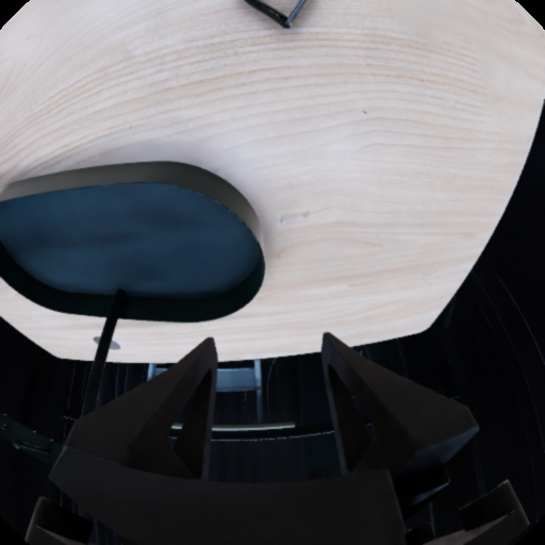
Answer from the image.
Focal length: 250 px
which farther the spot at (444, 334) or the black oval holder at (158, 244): The spot at (444, 334)
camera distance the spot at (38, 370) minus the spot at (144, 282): 75.9 centimeters
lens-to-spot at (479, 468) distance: 57.8 centimeters
